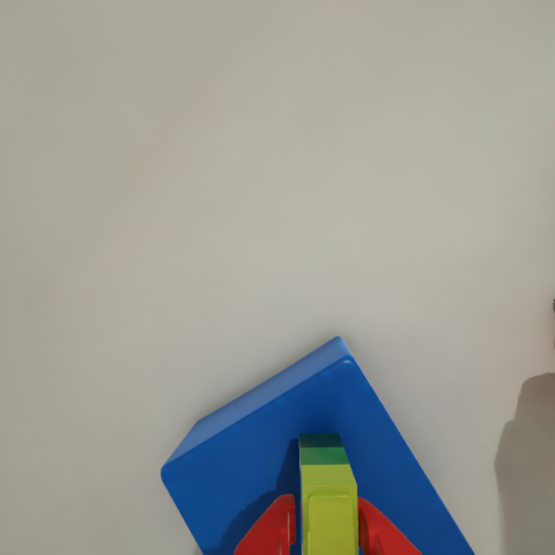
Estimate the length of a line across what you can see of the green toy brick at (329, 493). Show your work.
Physical size ≈ 1.6 cm
Opposite edges: (299, 495), (357, 493)
Apparent size = √((357 - 299)² + (495 - 493)²) = 58 px
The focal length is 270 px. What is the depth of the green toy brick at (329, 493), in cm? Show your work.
Depth = focal length × physical size / apparent size = 270 × 1.6 / 58 = 7.4 cm
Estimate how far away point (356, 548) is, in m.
0.076
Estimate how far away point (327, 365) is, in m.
0.125
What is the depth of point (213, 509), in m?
0.122
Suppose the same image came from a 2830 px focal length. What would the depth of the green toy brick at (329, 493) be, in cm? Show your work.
Depth = focal length × physical size / apparent size = 2830 × 1.6 / 58 = 78.1 cm
